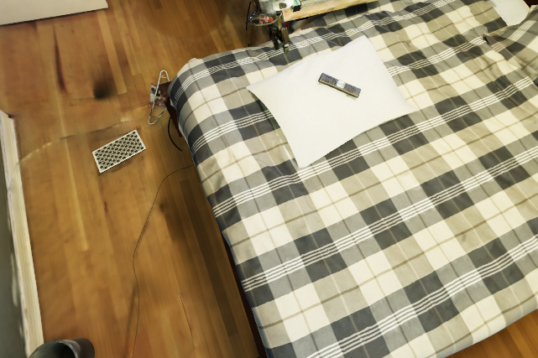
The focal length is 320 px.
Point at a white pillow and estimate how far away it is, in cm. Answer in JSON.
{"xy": [300, 102], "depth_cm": 135.1}
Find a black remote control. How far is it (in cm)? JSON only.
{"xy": [345, 86], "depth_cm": 136.6}
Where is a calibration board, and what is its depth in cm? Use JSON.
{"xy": [116, 151], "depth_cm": 197.6}
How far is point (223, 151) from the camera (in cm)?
133.6
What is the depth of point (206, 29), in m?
2.405
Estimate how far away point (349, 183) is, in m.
1.337
